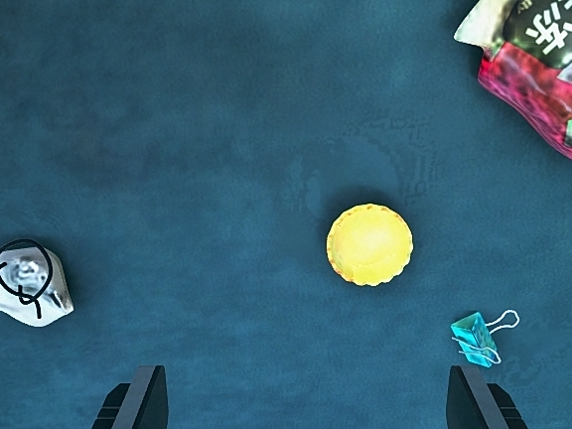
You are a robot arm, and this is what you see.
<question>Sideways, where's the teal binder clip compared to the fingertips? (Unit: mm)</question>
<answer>The lateral move that lines the hand up with the teal binder clip is 97 mm right.</answer>
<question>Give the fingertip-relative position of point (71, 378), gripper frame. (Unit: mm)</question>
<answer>For the jaws to reach point (71, 378), they need to travel 141 mm left, 107 mm down and 146 mm forward.</answer>
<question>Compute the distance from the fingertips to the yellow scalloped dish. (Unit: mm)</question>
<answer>The straight-line distance between the gripper tips and the yellow scalloped dish is 150 mm.</answer>
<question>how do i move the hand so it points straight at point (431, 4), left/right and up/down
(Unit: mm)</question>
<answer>The lateral and vertical move bringing the gripper in line with point (431, 4) is 64 mm right and 110 mm up.</answer>
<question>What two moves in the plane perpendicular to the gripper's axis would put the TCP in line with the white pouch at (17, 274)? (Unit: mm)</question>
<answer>To line the gripper up with the white pouch at (17, 274) in its own frame, it should move 149 mm left and 23 mm down.</answer>
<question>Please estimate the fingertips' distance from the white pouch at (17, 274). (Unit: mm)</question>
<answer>The white pouch at (17, 274) sits 193 mm from the gripper's fingertips.</answer>
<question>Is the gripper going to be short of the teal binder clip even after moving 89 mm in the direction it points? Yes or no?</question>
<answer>yes</answer>
